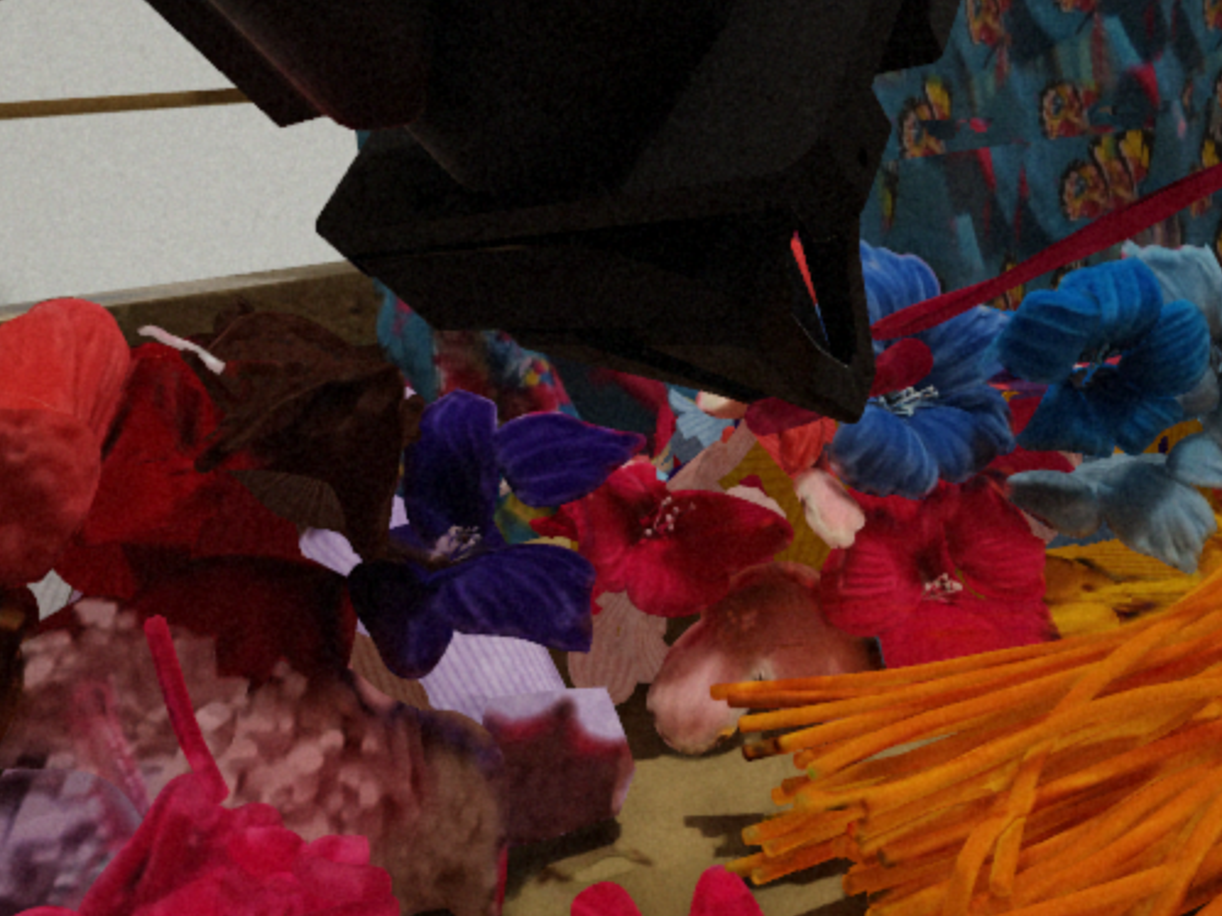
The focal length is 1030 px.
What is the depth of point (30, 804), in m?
0.283
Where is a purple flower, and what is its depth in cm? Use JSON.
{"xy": [456, 471], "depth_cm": 36.1}
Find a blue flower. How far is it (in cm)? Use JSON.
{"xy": [1088, 417], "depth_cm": 45.8}
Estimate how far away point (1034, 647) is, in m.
0.383
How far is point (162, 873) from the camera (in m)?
0.253
